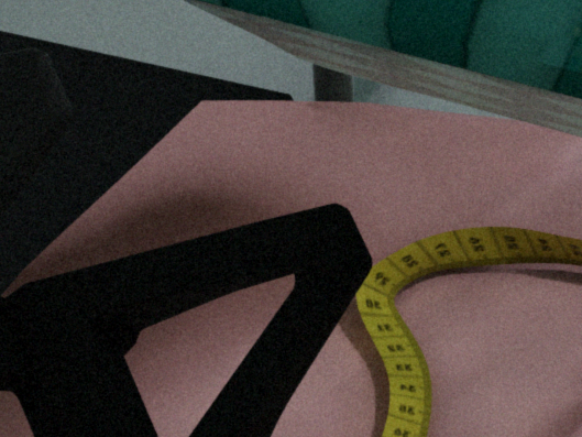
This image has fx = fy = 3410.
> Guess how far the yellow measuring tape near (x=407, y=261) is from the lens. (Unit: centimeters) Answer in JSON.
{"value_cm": 98.0}
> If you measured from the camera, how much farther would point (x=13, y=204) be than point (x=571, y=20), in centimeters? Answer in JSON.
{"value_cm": 61.1}
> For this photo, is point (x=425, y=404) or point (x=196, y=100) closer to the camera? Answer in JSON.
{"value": "point (x=425, y=404)"}
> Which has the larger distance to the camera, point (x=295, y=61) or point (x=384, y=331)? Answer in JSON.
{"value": "point (x=295, y=61)"}
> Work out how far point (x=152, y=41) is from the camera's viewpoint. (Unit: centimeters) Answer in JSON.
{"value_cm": 168.9}
